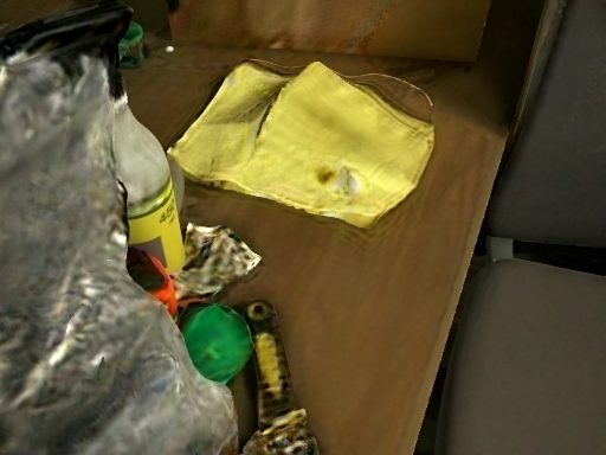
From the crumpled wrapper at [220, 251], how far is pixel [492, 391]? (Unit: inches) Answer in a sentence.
The distance separating the crumpled wrapper at [220, 251] and pixel [492, 391] is roughly 11.4 inches.

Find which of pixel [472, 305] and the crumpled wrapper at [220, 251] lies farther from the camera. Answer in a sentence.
Between pixel [472, 305] and the crumpled wrapper at [220, 251], the one lying at greater depth is pixel [472, 305].

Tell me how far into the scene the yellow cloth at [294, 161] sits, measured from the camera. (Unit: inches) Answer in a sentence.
The yellow cloth at [294, 161] is at a depth of 24.6 inches.

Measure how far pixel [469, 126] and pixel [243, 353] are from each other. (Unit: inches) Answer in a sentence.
The Euclidean distance from pixel [469, 126] to pixel [243, 353] measures 13.7 inches.

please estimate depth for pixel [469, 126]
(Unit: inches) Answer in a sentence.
The camera is separated from pixel [469, 126] by 27.4 inches.

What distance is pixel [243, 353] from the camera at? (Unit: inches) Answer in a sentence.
Along the camera's viewing axis, pixel [243, 353] is 19.7 inches out.

